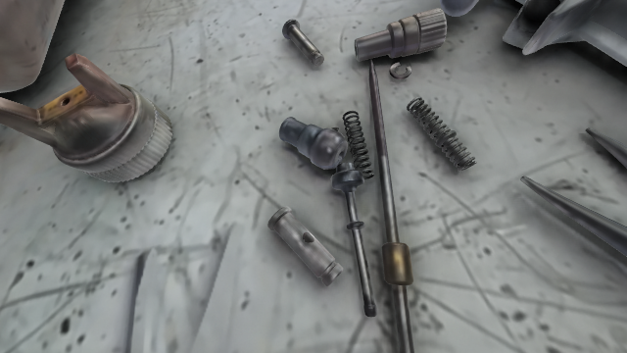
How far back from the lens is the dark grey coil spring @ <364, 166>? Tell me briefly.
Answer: Looks like 0.077 m.
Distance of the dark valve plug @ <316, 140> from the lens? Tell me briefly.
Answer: Close to 0.070 m.
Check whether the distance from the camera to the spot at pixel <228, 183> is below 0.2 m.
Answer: yes
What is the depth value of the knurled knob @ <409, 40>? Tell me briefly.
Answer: Close to 0.084 m.
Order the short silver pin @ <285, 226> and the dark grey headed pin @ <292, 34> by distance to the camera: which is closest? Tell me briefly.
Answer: The short silver pin is closest.
